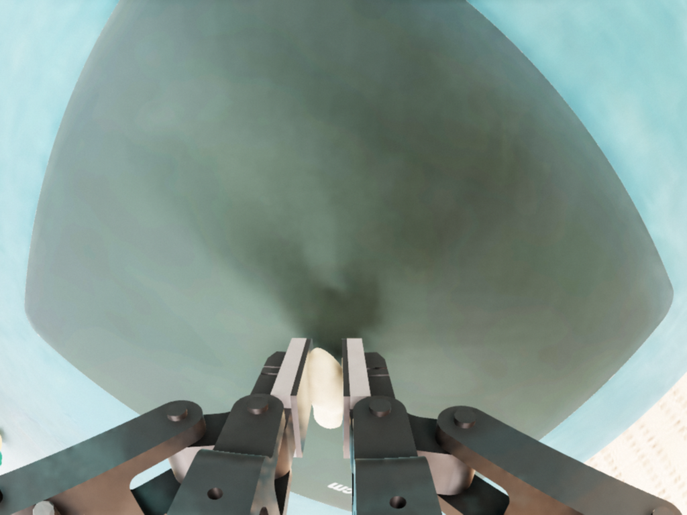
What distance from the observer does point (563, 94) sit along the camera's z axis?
3.64 inches

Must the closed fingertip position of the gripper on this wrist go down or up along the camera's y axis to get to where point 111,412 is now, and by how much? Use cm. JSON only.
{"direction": "down", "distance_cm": 6.0}

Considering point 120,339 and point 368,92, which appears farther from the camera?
point 120,339

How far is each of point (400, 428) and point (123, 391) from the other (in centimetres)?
16.3

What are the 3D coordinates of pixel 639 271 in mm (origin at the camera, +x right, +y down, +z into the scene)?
(141, 7, 116)

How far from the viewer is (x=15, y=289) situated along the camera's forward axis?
128mm

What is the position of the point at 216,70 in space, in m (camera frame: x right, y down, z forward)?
(-0.041, -0.060, 0.091)

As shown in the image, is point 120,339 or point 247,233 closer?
point 247,233

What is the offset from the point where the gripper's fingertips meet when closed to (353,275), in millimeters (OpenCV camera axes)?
(9, -32, 10)

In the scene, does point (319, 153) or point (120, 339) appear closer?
point (319, 153)

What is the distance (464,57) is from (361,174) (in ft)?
0.17

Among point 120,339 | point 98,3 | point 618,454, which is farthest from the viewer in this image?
point 618,454

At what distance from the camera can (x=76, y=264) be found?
118mm

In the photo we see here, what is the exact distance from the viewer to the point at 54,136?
98 mm

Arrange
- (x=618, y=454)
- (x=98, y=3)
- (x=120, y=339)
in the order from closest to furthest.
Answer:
1. (x=98, y=3)
2. (x=120, y=339)
3. (x=618, y=454)

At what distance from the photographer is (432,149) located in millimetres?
100

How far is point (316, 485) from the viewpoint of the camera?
6.81 inches

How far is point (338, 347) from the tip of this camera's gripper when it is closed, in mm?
22

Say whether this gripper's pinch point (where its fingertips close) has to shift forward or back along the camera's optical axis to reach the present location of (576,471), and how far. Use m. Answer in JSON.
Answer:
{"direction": "back", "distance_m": 0.065}

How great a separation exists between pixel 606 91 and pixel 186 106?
15.4 cm

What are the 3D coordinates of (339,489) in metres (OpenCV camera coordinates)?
(-0.003, 0.144, 0.175)

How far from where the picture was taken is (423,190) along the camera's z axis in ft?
0.35

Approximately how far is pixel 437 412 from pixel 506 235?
0.09m

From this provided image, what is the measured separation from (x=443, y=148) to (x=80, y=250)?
15.1 centimetres

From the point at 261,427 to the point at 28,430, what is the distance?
0.35 meters

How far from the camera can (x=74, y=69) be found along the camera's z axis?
0.290 feet

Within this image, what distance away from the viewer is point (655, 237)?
4.40 inches
